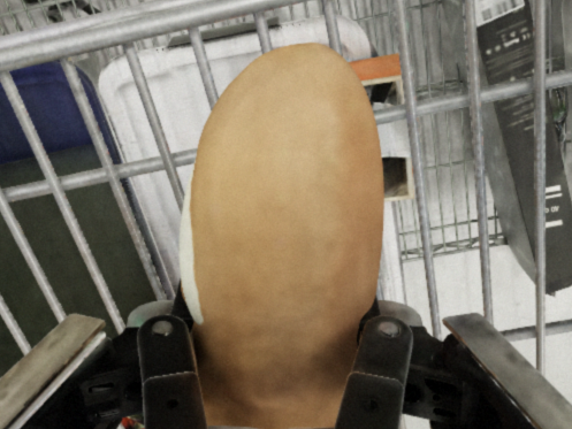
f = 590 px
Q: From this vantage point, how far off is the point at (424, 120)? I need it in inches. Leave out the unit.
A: 37.7
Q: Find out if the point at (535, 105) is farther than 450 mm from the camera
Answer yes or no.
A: No
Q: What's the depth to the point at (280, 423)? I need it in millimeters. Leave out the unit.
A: 152
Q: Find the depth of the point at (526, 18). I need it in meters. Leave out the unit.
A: 0.625
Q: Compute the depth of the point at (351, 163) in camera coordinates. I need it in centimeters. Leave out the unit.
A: 13.2
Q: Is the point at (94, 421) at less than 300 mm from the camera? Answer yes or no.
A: Yes
